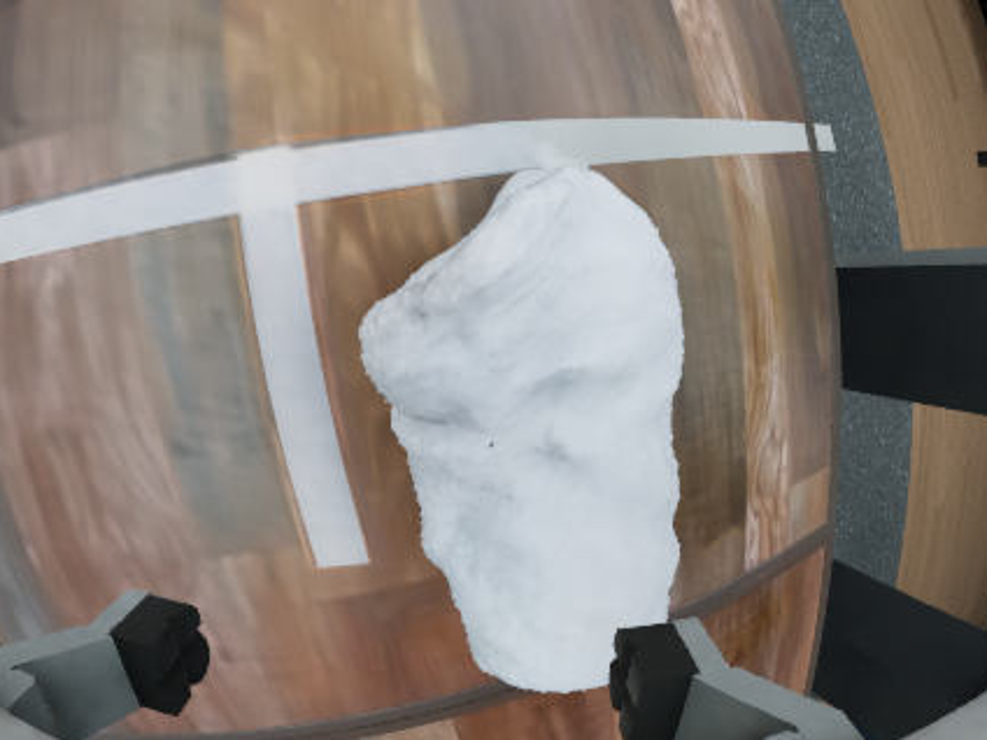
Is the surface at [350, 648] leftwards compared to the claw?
Yes
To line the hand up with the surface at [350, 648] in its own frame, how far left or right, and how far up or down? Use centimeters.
Left by 5.4 cm, down by 13.1 cm
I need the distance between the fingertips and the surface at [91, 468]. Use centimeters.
21.3 cm
